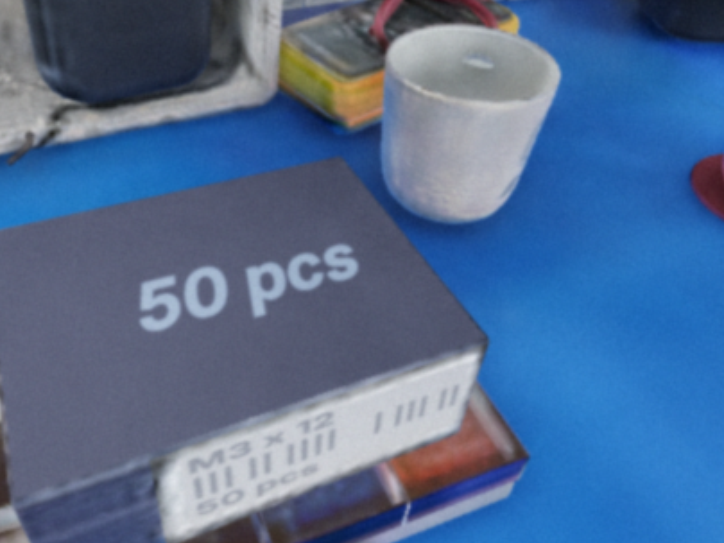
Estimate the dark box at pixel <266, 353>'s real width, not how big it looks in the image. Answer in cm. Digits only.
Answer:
13.8
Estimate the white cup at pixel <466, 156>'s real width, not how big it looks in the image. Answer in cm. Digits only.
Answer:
7.8
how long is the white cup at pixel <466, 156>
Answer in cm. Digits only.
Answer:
11.2
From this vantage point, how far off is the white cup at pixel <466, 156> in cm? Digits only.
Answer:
32.7
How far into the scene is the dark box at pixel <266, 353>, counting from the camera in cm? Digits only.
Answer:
19.9
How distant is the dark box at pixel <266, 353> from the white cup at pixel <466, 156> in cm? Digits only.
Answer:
17.2
